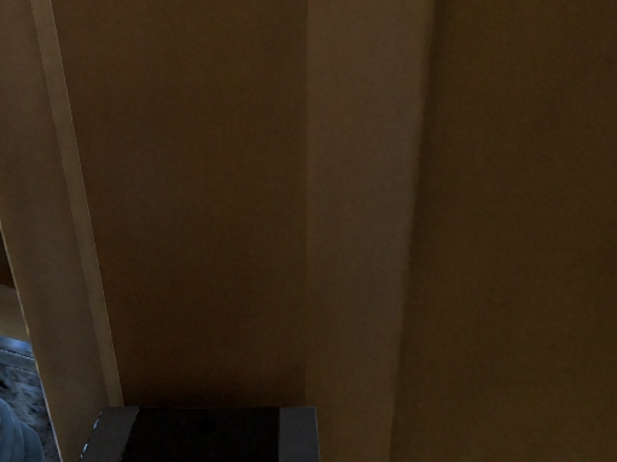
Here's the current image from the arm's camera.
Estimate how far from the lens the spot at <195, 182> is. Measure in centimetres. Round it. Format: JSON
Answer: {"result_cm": 10}
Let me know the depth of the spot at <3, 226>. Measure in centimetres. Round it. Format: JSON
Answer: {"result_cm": 10}
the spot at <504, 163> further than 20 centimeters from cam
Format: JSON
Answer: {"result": false}
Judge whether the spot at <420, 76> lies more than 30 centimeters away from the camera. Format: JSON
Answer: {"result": false}
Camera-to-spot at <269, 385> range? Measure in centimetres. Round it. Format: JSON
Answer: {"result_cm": 12}
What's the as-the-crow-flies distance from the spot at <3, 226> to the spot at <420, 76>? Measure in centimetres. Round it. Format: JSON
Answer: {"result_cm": 6}
